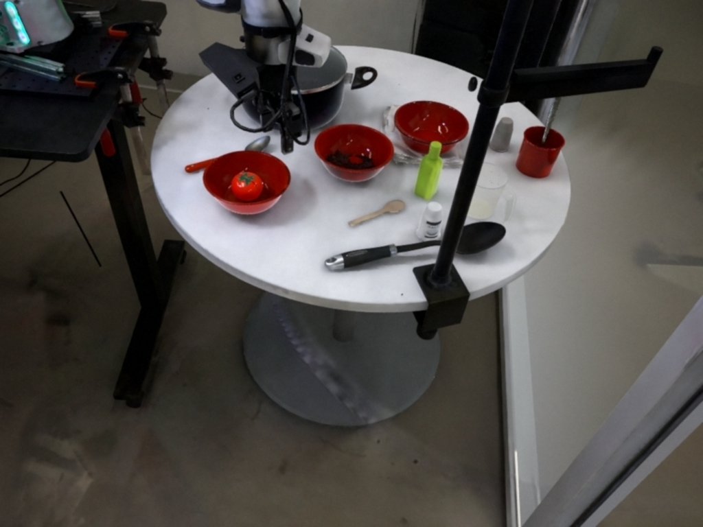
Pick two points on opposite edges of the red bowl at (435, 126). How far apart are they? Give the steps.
True size ≈ 16.3 cm
Edges: (394, 120), (468, 124)
Apparent size = √((468 − 394)² + (124 − 120)²) = 74 px
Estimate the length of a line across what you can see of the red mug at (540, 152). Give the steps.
True size ≈ 7.9 cm
Edges: (520, 147), (557, 157)
Apparent size = √((557 − 520)² + (157 − 147)²) = 38 px
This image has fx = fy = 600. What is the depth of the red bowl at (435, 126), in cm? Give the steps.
Distance = focal length × true size ÷ apparent size = 600 × 16.3 ÷ 74 = 132.2 cm
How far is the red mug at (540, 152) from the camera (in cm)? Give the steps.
Distance = focal length × true size ÷ apparent size = 600 × 7.9 ÷ 38 = 124.7 cm
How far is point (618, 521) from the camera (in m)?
1.526
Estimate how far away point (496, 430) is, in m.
1.677
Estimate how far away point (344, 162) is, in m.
1.252
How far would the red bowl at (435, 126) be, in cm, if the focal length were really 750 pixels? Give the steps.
Distance = focal length × true size ÷ apparent size = 750 × 16.3 ÷ 74 = 165.2 cm
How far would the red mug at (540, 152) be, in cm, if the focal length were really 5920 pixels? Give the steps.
Distance = focal length × true size ÷ apparent size = 5920 × 7.9 ÷ 38 = 1230.7 cm
